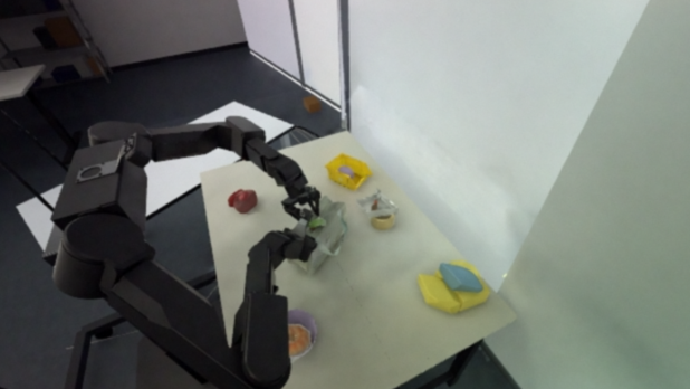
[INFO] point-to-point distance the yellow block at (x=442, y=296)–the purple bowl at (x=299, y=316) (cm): 42
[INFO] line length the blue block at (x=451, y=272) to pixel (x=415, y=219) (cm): 34
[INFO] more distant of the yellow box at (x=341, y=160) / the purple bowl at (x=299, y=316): yellow box
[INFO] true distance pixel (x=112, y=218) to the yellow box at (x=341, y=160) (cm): 96
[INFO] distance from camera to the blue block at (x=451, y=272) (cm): 88
